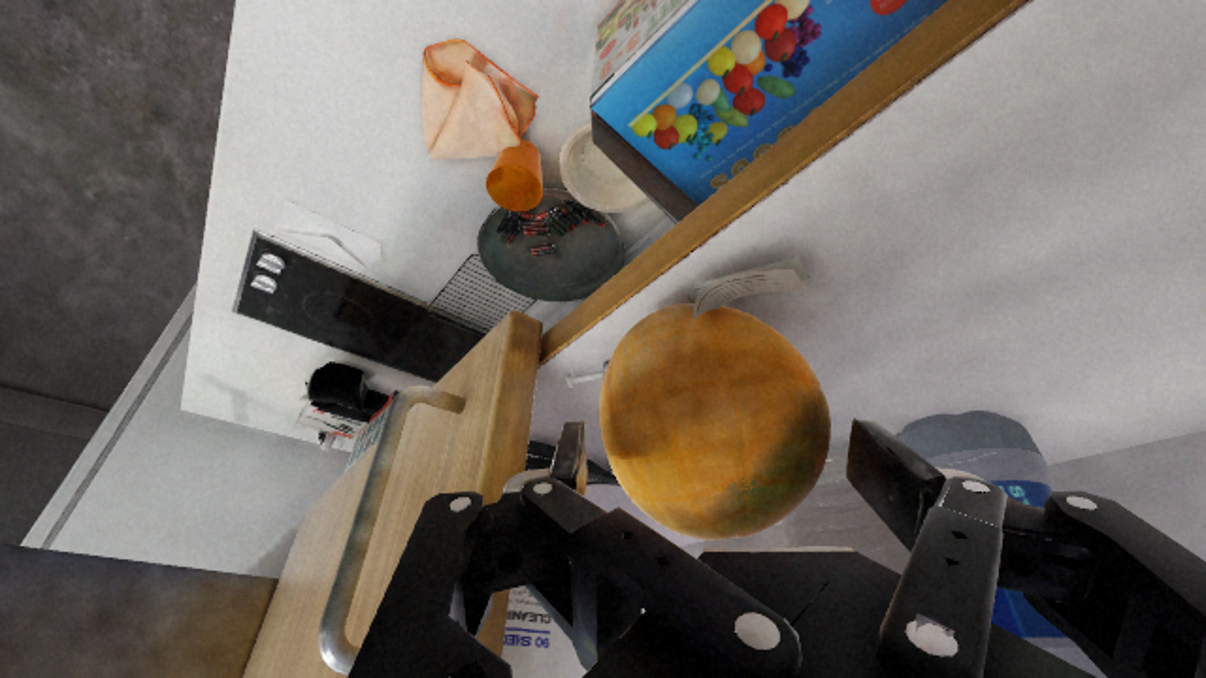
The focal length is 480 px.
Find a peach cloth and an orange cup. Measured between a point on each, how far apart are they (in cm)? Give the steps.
Peach cloth: pixel (494, 115), depth ≈ 65.1 cm
Orange cup: pixel (521, 179), depth ≈ 73.5 cm
Offset across the image ≈ 6.3 cm
Depth offset = 73.5 − 65.1 = 8.4 cm
Straight-line distance = √(offset across the image² + depth offset²) = √(6.3² + 8.4²) = 10.5 cm
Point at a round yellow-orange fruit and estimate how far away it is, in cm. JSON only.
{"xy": [703, 447], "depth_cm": 14.0}
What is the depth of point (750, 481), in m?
0.14
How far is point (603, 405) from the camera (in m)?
0.17
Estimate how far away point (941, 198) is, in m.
0.15
